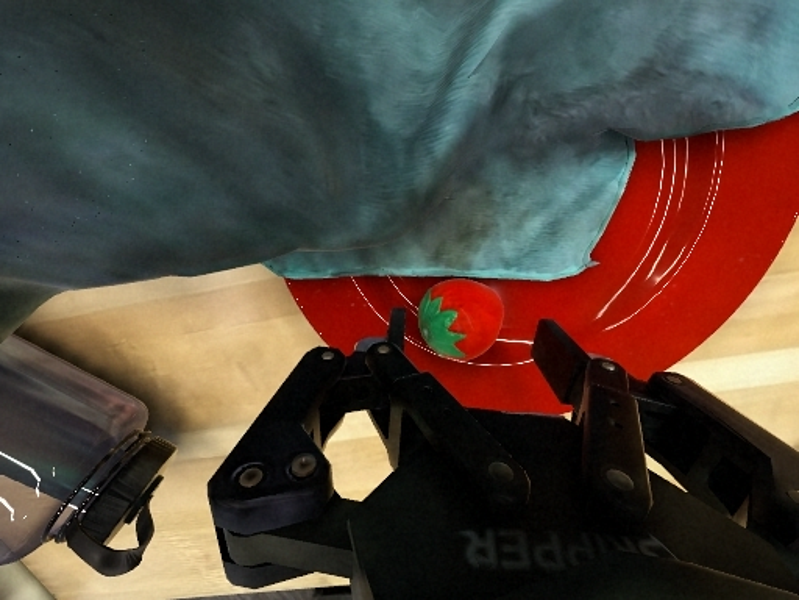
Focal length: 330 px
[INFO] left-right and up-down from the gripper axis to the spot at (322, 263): left: 7.4 cm / up: 2.8 cm
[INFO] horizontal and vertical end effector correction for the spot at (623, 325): right: 9.4 cm / down: 1.1 cm
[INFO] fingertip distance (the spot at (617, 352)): 9.8 cm
